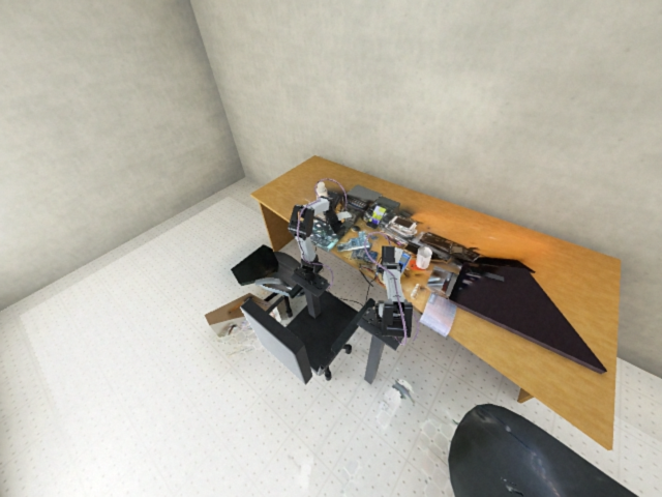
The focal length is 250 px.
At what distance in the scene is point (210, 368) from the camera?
1858 millimetres

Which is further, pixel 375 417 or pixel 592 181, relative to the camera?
pixel 375 417

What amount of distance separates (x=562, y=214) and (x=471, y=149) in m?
0.655

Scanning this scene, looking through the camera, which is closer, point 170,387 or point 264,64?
point 170,387

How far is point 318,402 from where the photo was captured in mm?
1681

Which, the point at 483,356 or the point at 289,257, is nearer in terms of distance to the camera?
the point at 483,356

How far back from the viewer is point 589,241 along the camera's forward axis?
150.1 centimetres

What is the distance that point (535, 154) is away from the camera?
1.419 meters

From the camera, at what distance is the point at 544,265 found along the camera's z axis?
1430mm

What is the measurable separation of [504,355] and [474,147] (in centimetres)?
121.2

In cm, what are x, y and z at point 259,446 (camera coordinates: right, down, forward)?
(-43.5, 119.8, 153.1)

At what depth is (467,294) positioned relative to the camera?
4.241 ft

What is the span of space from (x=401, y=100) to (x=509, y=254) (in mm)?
1194

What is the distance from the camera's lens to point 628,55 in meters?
1.036

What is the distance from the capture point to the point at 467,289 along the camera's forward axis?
1314 millimetres

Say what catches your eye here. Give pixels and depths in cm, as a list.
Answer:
- flat black panel (492, 261): 145.4 cm
- bubble wrap bag (438, 310): 126.0 cm
- dark rectangular slab (469, 256): 146.4 cm
- shiny square plate (440, 285): 134.8 cm
- dark office chair (277, 282): 163.6 cm

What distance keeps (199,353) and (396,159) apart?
213.5 centimetres

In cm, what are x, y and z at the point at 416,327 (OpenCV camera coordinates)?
(67.9, 62.9, 201.2)
